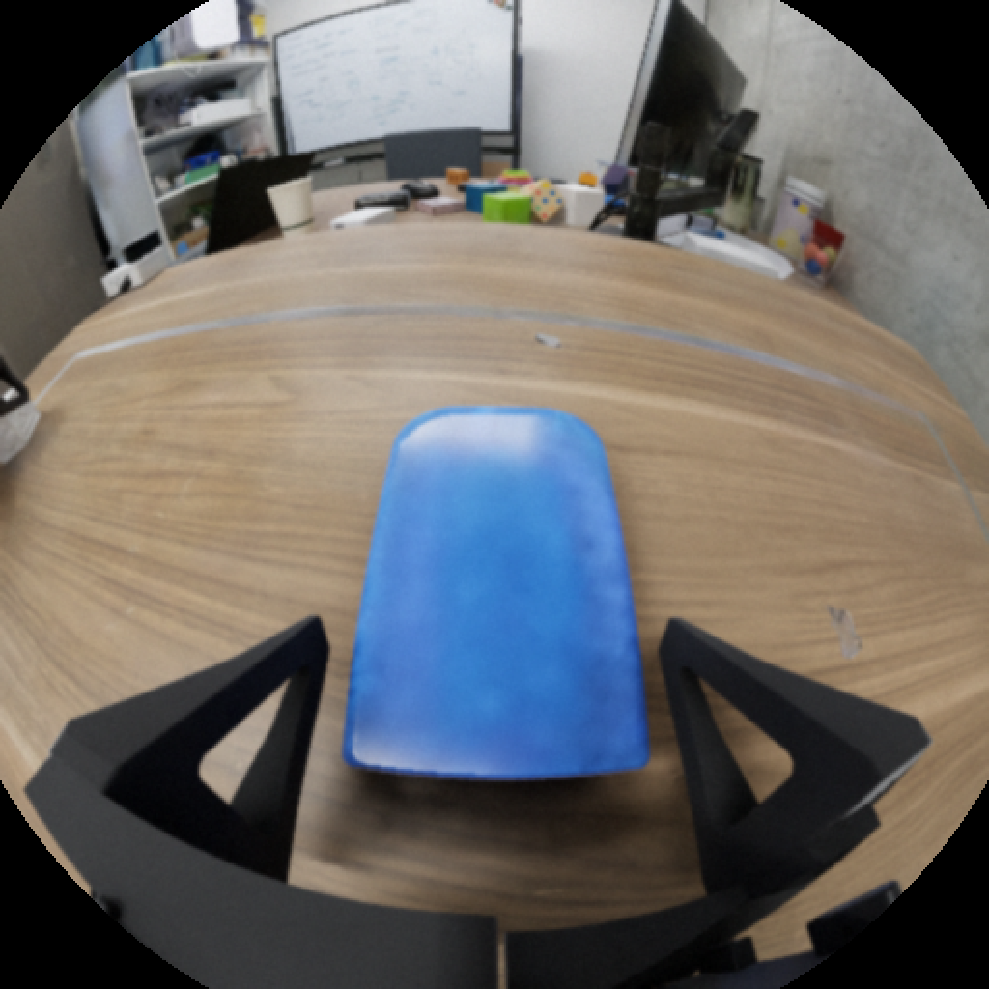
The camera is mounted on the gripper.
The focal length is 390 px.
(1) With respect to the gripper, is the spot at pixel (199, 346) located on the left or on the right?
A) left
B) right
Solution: A
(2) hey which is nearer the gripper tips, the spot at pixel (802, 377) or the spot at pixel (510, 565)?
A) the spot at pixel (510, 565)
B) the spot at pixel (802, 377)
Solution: A
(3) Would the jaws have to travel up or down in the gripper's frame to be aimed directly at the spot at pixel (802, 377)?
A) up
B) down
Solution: A
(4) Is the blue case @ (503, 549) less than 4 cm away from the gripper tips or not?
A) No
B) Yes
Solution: B
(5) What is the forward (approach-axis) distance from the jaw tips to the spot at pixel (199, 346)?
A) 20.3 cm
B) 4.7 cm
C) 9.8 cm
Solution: A
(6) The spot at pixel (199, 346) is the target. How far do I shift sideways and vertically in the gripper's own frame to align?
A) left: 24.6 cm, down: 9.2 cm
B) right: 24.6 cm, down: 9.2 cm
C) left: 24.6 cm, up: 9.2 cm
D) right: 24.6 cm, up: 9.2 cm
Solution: C
